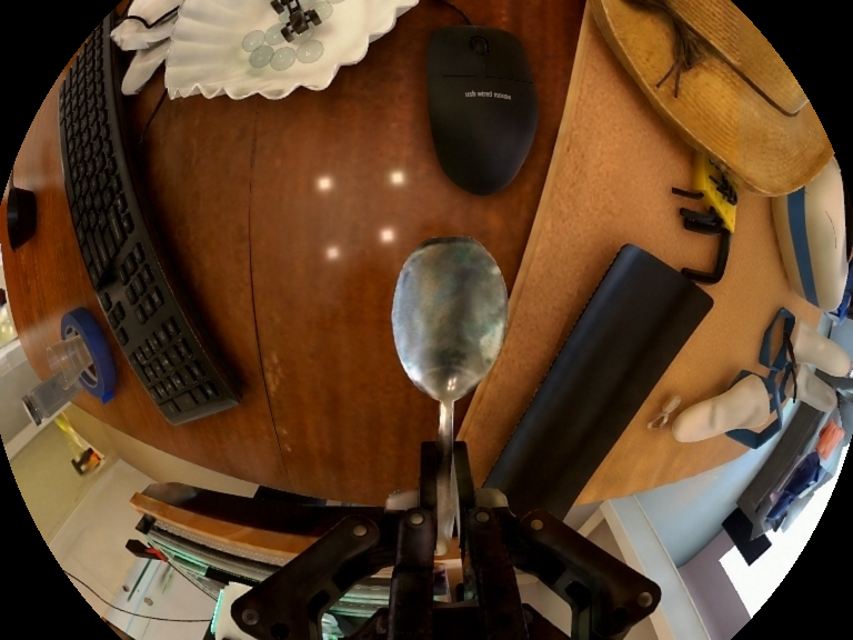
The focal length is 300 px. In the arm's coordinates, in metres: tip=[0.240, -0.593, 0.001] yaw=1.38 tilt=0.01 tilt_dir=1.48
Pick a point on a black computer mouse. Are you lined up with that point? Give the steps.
Black computer mouse: pixel (484, 100)
Going straight down, the gripper lands at: (436, 371)
Error right in the picture: about 0.021 m
Error up in the picture: about 0.164 m
Picture right, in the arm's axes = (cos(yaw), sin(yaw)) = (cos(1.38), sin(1.38)) = (0.190, 0.982)
Picture up, in the arm's axes = (-sin(yaw), cos(yaw)) = (-0.982, 0.190)
Move = error right * picture right + error up * picture up = 0.021 * (0.190, 0.982) + 0.164 * (-0.982, 0.190) = (-0.157, 0.052) m
New position = tip + move = (0.240, -0.593) + (-0.157, 0.052) = (0.083, -0.541) m
Length of the move = sqrt((-0.157)^2 + 0.052^2) = 0.165 m
Lined up (within 0.02 m)? 0.165 >= 0.02, so no
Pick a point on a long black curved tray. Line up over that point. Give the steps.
Long black curved tray: pixel (571, 433)
Going straight down, the gripper lands at: (436, 371)
Error right in the picture: about 0.111 m
Error up in the picture: about -0.057 m
Picture right, in the arm's axes = (cos(yaw), sin(yaw)) = (cos(1.38), sin(1.38)) = (0.190, 0.982)
Picture up, in the arm's axes = (-sin(yaw), cos(yaw)) = (-0.982, 0.190)
Move = error right * picture right + error up * picture up = 0.111 * (0.190, 0.982) + (-0.057) * (-0.982, 0.190) = (0.077, 0.098) m
New position = tip + move = (0.240, -0.593) + (0.077, 0.098) = (0.317, -0.495) m
Length of the move = sqrt(0.077^2 + 0.098^2) = 0.125 m
Lined up before moving (within 0.02 m)? 0.125 >= 0.02, so no
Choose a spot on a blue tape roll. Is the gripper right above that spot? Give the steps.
Blue tape roll: pixel (90, 329)
Going straight down, the gripper lands at: (436, 371)
Error right in the picture: about -0.366 m
Error up in the picture: about 0.033 m
Picture right, in the arm's axes = (cos(yaw), sin(yaw)) = (cos(1.38), sin(1.38)) = (0.190, 0.982)
Picture up, in the arm's axes = (-sin(yaw), cos(yaw)) = (-0.982, 0.190)
Move = error right * picture right + error up * picture up = -0.366 * (0.190, 0.982) + 0.033 * (-0.982, 0.190) = (-0.102, -0.353) m
New position = tip + move = (0.240, -0.593) + (-0.102, -0.353) = (0.138, -0.946) m
Length of the move = sqrt((-0.102)^2 + (-0.353)^2) = 0.367 m
Lined up (within 0.02 m)? 0.367 >= 0.02, so no
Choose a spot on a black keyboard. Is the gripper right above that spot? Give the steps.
Black keyboard: pixel (130, 269)
Going straight down, the gripper lands at: (436, 371)
Error right in the picture: about -0.237 m
Error up in the picture: about 0.089 m
Picture right, in the arm's axes = (cos(yaw), sin(yaw)) = (cos(1.38), sin(1.38)) = (0.190, 0.982)
Picture up, in the arm's axes = (-sin(yaw), cos(yaw)) = (-0.982, 0.190)
Move = error right * picture right + error up * picture up = -0.237 * (0.190, 0.982) + 0.089 * (-0.982, 0.190) = (-0.132, -0.216) m
New position = tip + move = (0.240, -0.593) + (-0.132, -0.216) = (0.108, -0.809) m
Length of the move = sqrt((-0.132)^2 + (-0.216)^2) = 0.253 m
Lined up (within 0.02 m)? 0.253 >= 0.02, so no
